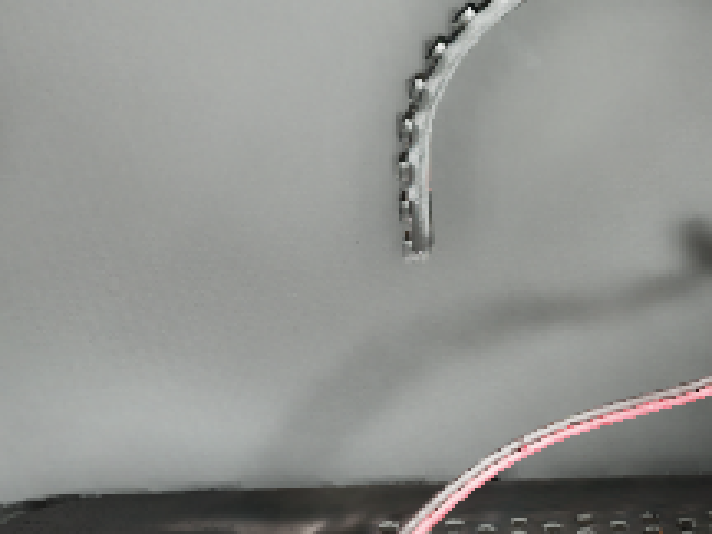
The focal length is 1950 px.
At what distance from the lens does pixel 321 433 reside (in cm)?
28.4

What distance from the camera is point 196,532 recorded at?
10.65 inches

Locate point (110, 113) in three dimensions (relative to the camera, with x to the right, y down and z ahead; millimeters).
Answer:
(-34, -21, 273)

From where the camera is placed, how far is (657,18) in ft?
0.865

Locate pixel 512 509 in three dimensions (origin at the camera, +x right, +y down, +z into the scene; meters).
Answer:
(0.022, 0.034, 0.270)

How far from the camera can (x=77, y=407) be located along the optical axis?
11.25 inches

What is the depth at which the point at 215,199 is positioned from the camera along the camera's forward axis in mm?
275

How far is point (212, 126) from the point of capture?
273 mm

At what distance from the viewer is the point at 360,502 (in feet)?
0.905

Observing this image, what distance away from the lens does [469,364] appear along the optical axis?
0.279 meters

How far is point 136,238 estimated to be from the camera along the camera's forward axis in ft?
0.912
